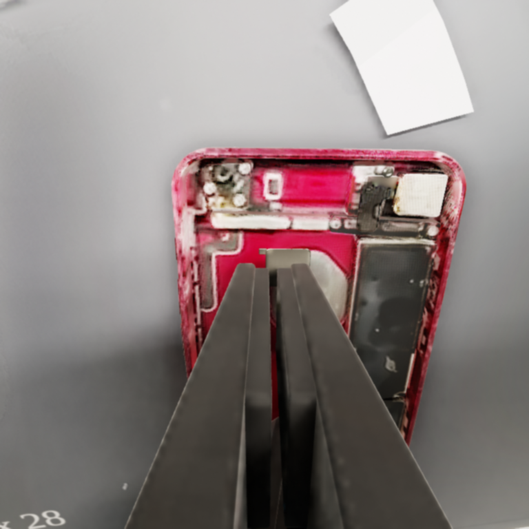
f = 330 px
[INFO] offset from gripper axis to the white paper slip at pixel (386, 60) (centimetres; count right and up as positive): [2.3, 5.3]
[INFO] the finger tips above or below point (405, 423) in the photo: above
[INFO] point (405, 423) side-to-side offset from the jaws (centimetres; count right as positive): 4.0
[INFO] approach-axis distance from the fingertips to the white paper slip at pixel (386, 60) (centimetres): 0.9
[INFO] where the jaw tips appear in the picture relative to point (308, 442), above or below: above
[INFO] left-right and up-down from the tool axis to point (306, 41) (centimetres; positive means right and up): [0.7, 5.7]
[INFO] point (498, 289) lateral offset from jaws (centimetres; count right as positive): 6.1
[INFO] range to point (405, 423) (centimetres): 9.8
